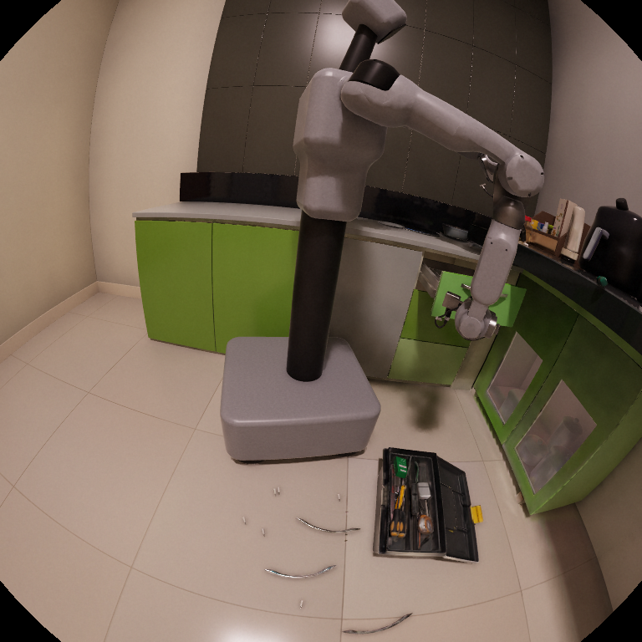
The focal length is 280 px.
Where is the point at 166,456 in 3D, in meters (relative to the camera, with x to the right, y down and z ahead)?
(-0.554, 0.488, 0.838)

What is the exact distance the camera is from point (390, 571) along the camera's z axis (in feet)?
1.93

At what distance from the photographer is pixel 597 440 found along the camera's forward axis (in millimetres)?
509

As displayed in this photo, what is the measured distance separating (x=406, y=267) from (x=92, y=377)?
61.82 inches

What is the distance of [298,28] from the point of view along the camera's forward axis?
0.98 m

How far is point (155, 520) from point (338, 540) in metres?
0.57

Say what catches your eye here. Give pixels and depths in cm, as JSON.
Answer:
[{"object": "cream cylinder", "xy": [576, 232], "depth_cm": 75.1}, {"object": "drawer", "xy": [410, 360], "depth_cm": 134.0}, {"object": "black toolbox", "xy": [452, 530], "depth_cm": 65.6}, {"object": "green cabinet door", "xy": [568, 425], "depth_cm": 66.1}]

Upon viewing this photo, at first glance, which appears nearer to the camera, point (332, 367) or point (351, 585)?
point (351, 585)

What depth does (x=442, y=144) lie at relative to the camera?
17.74 inches

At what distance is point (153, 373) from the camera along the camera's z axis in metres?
1.20

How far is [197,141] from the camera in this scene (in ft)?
4.39

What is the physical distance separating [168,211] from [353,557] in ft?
4.90

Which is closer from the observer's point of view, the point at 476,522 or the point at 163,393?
the point at 476,522

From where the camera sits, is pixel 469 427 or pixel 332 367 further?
pixel 469 427

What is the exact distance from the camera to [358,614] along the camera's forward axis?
0.46 m

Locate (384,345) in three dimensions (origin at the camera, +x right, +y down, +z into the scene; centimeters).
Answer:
(29.7, 11.6, 131.2)

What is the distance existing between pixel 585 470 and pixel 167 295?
1.89m

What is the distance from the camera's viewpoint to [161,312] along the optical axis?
52.08 inches
